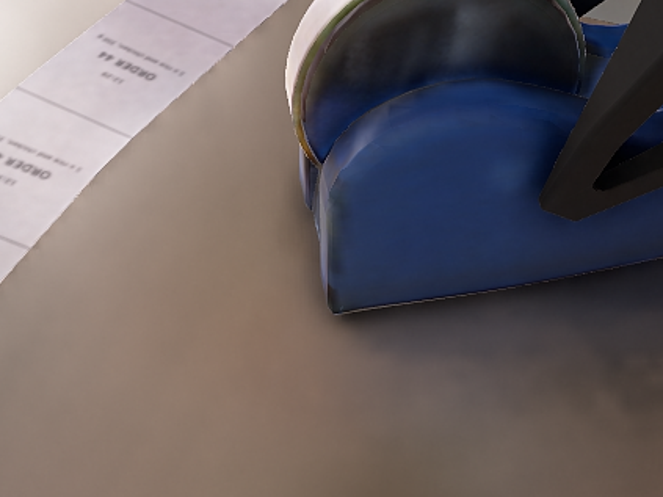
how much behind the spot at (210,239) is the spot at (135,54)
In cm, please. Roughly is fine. about 6 centimetres
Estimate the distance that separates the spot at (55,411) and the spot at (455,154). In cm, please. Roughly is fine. about 14 centimetres
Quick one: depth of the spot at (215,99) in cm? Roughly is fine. about 37 centimetres
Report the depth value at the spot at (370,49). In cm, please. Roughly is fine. about 26 centimetres
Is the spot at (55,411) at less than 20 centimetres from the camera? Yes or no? no
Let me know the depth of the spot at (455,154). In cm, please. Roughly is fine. about 27 centimetres
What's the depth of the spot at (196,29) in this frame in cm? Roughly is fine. about 40 centimetres
